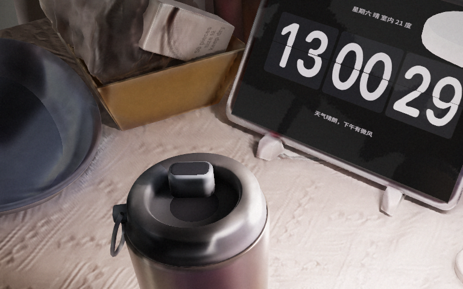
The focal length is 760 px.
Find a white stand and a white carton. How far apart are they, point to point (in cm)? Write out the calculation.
White stand: pixel (269, 150), depth ≈ 74.0 cm
White carton: pixel (180, 30), depth ≈ 75.1 cm
Offset across the image ≈ 14.8 cm
Depth offset = 75.1 - 74.0 = 1.1 cm
Total distance = √(offset across the image² + depth offset²) = √(14.8² + 1.1²) = 14.8 cm
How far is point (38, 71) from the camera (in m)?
0.87
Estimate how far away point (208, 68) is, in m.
0.78
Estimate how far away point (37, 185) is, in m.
0.72
